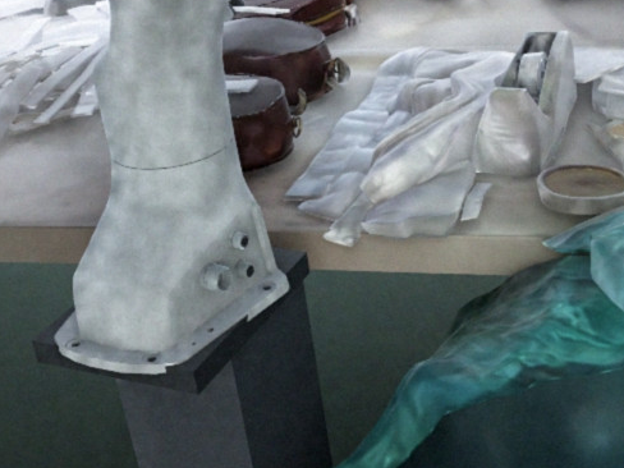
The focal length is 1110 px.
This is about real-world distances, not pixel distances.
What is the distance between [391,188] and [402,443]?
305 mm

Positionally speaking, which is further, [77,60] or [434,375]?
[77,60]

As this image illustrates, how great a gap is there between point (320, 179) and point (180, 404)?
308 mm

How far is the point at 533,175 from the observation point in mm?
1182

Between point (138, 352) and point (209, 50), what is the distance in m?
0.259

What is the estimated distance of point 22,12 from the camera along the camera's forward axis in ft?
6.648

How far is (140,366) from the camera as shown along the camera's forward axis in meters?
0.923

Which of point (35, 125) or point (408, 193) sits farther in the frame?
point (35, 125)

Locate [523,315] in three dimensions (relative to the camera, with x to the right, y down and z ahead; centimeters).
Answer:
(19.4, 7.5, 101.1)

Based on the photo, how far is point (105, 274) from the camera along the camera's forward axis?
0.941 metres

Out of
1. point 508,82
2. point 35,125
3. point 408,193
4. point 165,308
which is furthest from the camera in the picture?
point 35,125

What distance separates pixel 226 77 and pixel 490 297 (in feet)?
1.567

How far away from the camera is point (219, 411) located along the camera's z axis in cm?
102.8

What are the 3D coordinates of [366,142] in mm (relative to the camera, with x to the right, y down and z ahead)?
(64, -107, 1301)

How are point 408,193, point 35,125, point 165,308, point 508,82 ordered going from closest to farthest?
point 165,308
point 408,193
point 508,82
point 35,125

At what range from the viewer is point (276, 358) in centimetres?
106.3

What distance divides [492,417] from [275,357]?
261 mm

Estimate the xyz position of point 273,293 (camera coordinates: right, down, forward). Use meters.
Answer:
(-0.035, 0.053, 0.997)

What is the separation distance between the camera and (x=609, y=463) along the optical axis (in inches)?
44.45

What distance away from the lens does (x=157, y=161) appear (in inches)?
37.00

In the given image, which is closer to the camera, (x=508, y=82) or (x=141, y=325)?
(x=141, y=325)

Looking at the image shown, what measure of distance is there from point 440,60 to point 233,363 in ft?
2.073

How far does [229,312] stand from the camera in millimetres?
975
